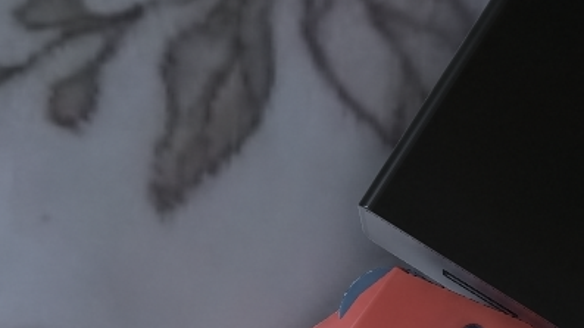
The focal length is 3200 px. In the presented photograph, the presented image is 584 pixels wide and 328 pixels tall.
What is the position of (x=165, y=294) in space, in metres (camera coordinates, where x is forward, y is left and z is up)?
(0.476, 0.019, -0.019)

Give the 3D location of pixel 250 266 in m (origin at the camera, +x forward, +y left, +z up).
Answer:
(0.476, 0.006, -0.015)

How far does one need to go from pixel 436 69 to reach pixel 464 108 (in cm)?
3.2

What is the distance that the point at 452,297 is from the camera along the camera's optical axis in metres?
0.450

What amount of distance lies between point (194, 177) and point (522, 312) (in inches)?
2.33

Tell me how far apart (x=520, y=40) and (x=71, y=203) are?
0.075 meters

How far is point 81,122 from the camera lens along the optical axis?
48.1 centimetres

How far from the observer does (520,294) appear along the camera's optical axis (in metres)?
0.442

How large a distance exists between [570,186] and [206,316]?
0.063 m

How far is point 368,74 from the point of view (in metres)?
0.479

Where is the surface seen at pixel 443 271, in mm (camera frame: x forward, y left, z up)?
(456, -22, -15)

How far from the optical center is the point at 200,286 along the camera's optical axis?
1.561ft

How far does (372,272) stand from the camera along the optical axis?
1.485 feet

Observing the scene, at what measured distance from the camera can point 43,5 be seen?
485 millimetres

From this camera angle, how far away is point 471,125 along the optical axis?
17.61 inches

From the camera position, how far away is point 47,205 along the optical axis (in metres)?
0.479
